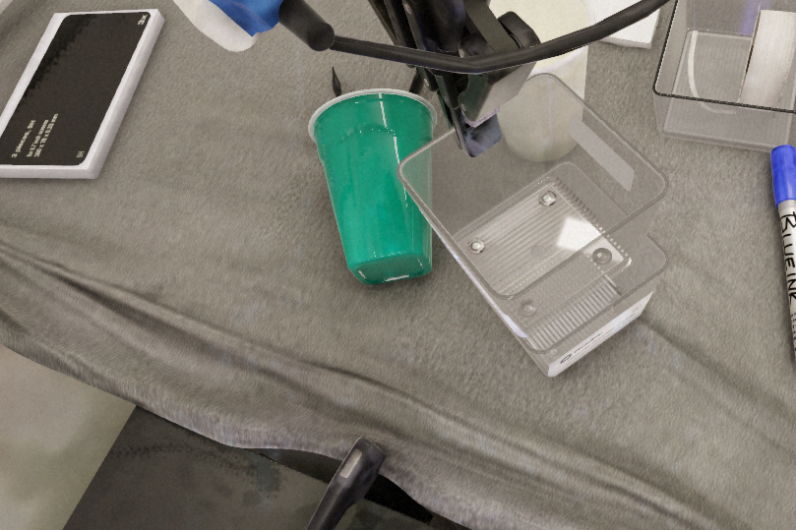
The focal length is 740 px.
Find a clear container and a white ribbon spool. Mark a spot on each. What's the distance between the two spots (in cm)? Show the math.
Clear container: pixel (621, 189), depth ≈ 39.2 cm
White ribbon spool: pixel (761, 64), depth ≈ 51.1 cm
Difference in the image plane ≈ 15.5 cm
Depth difference = 51.1 - 39.2 = 11.9 cm
Straight-line distance = √(difference in the image plane² + depth difference²) = √(15.5² + 11.9²) = 19.5 cm
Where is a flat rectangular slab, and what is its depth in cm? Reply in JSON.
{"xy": [87, 68], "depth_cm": 71.2}
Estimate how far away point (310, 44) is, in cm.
19.9
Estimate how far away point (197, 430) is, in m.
0.503
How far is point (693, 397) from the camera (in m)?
0.477
